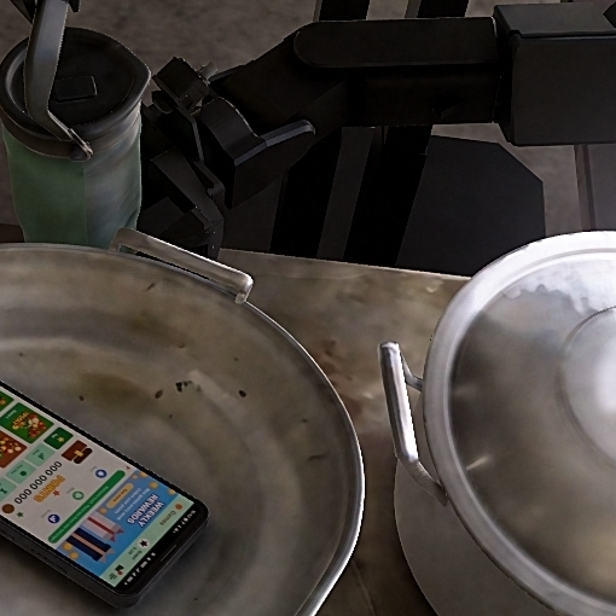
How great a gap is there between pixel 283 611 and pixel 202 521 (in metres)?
0.081

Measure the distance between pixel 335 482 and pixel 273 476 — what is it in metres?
0.038

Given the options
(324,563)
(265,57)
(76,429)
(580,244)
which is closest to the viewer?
(324,563)

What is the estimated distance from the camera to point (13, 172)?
93.8cm

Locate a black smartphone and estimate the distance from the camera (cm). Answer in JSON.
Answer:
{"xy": [73, 530], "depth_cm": 80.1}

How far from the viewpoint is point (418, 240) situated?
1991 mm

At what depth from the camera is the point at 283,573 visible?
78.9cm

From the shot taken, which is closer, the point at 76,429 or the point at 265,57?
the point at 76,429

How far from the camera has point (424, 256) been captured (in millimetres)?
1977

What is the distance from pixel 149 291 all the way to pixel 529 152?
1.603 metres

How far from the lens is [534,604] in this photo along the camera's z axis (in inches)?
33.34

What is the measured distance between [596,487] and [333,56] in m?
0.397

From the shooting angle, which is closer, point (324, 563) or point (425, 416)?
point (324, 563)

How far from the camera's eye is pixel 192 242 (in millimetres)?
1004

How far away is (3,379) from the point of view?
2.912 ft

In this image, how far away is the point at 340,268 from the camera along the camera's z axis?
1.112m

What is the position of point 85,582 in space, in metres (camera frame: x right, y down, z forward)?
(-0.113, 0.140, 0.782)

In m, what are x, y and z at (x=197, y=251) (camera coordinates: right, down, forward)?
(-0.075, -0.038, 1.028)
